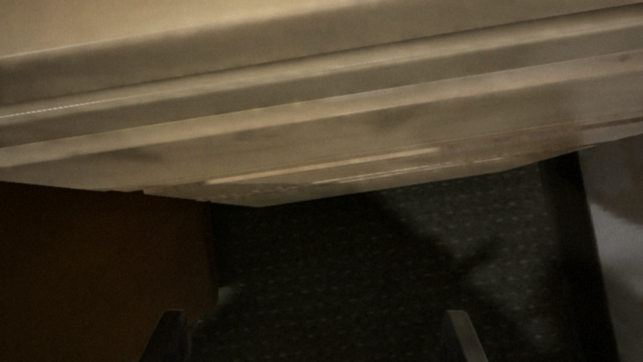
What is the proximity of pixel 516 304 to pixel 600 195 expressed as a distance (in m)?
0.239

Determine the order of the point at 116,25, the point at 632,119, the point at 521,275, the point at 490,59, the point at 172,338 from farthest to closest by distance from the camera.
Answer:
the point at 521,275
the point at 632,119
the point at 172,338
the point at 490,59
the point at 116,25

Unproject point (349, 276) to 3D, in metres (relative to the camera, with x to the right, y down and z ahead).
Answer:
(0.049, 0.166, 0.750)

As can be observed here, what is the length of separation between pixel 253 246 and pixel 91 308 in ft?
1.393

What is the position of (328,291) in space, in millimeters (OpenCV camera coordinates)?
(12, 193, 749)

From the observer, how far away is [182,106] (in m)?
0.105

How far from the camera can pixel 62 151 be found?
13.9 cm

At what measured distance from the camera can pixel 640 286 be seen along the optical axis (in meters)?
0.541

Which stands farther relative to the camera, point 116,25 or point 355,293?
point 355,293

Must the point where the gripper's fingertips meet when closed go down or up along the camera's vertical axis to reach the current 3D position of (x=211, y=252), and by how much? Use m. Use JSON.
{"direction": "down", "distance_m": 0.066}

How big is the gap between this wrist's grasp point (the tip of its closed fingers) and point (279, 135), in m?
0.065

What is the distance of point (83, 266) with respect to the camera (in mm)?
340

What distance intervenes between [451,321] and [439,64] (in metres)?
0.080

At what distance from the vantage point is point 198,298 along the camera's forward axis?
1.929 ft

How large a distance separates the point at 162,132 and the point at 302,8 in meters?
0.086

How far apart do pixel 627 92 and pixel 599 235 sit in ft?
1.763

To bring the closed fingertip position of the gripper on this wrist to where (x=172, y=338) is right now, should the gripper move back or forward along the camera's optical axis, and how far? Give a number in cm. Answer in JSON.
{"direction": "back", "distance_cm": 2.8}

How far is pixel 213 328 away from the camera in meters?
0.755

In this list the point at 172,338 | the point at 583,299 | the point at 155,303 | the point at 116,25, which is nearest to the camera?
the point at 116,25

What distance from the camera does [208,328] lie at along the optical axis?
0.755 metres

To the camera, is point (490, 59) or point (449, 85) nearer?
point (490, 59)

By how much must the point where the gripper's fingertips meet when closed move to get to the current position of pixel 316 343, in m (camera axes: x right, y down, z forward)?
(-0.006, 0.236, 0.585)

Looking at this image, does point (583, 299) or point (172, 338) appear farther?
point (583, 299)

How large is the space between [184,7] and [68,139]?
0.092 metres

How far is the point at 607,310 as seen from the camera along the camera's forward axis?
61.4 centimetres

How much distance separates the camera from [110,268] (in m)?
0.379

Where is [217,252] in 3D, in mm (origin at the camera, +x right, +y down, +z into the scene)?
(-186, 128, 766)
